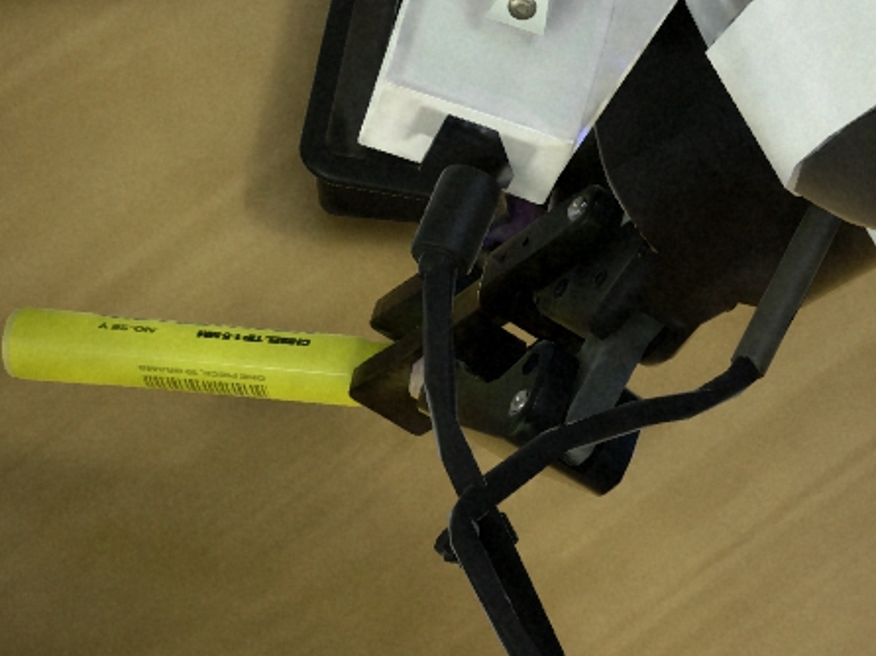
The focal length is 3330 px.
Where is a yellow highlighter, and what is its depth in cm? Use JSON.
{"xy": [116, 344], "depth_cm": 81.1}
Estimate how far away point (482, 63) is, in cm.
59.7
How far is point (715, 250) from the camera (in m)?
0.672
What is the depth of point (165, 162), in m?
0.923
